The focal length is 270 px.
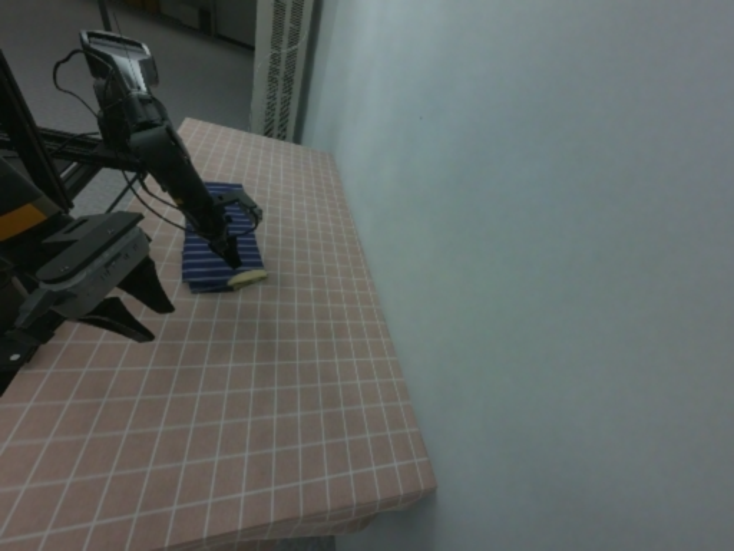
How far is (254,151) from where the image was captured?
1038 mm

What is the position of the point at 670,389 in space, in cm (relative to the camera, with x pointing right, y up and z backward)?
(23.7, -8.9, -21.0)

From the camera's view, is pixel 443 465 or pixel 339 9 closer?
pixel 443 465

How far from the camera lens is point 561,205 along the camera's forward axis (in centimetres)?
29.4

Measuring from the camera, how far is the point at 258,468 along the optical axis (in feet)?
1.28

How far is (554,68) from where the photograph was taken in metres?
0.31

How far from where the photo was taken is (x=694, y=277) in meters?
0.20

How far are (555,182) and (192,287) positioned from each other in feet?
2.06

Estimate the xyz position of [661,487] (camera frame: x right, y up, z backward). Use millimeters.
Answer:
(231, -166, -211)

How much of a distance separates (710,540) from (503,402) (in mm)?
171

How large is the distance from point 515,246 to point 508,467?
10.85 inches

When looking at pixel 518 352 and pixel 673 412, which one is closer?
pixel 673 412

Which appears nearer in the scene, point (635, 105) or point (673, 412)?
point (673, 412)

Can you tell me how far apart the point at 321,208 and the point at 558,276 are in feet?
2.48

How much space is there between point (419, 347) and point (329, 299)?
24.6cm

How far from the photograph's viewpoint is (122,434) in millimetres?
368

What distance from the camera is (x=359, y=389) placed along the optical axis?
0.52 m

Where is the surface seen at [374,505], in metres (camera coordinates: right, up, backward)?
(0.012, -0.352, -0.411)

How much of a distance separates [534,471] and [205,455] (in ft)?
1.40

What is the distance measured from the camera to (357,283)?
28.37 inches

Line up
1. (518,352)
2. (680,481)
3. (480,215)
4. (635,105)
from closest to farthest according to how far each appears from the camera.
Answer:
(680,481)
(635,105)
(518,352)
(480,215)

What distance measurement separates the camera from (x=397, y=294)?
0.61m

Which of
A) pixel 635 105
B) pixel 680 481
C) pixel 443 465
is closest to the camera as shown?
pixel 680 481
